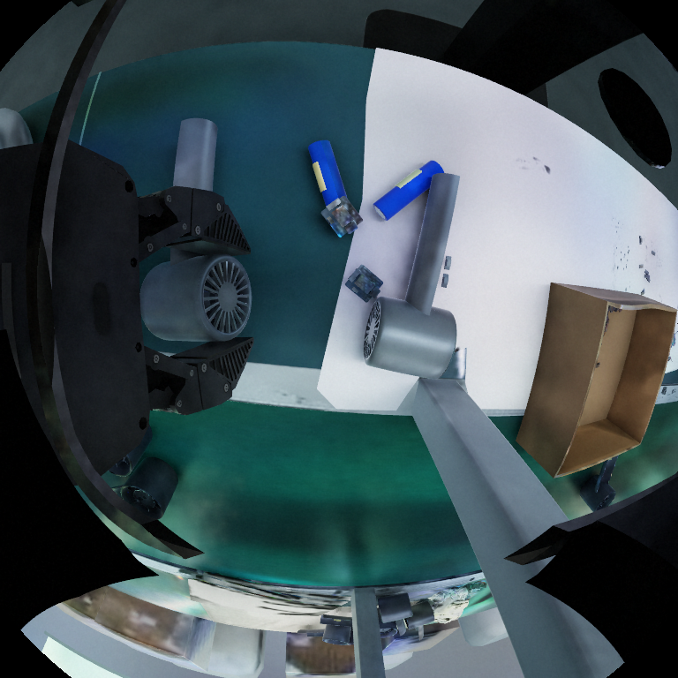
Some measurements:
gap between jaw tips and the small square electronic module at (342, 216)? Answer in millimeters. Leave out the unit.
102
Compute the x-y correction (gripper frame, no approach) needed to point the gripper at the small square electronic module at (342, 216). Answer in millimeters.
74 to the right, then 62 up
